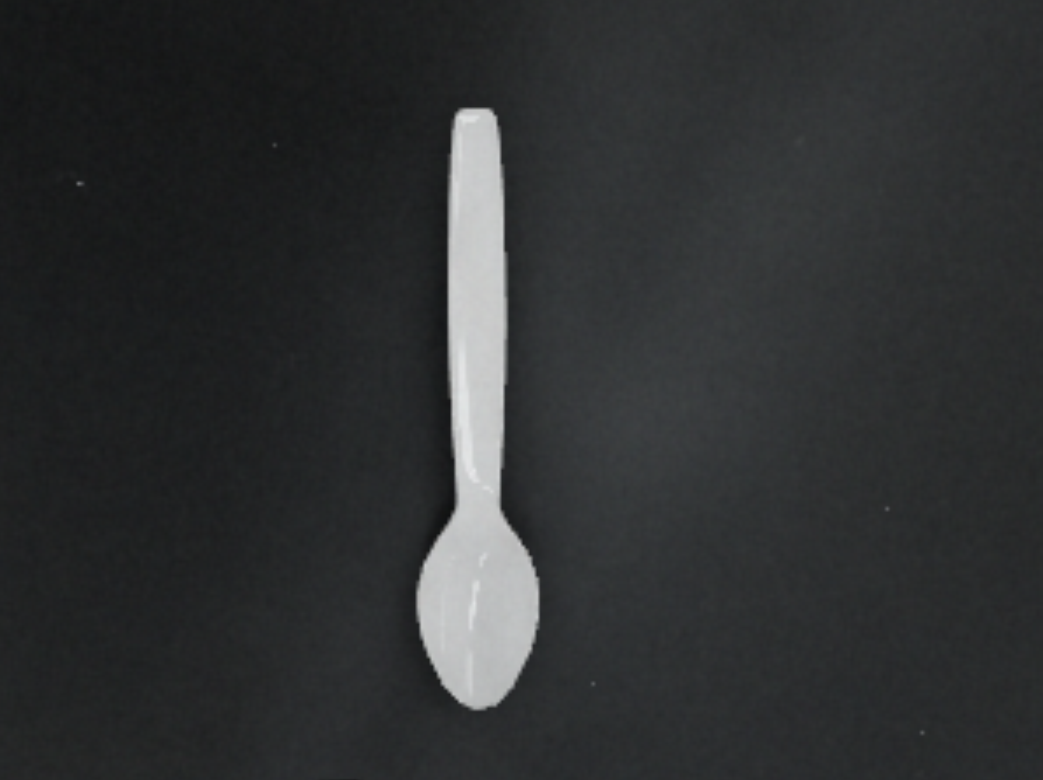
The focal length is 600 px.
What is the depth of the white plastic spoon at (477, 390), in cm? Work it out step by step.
True size ≈ 14.8 cm
Opposite edges: (477, 109), (477, 710)
Apparent size = 710 - 109 = 601 px
Distance = focal length * true size / apparent size = 600 * 14.8 / 601 = 14.8 cm
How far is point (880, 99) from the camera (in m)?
0.128
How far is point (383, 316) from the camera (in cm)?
14.4
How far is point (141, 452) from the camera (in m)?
0.155
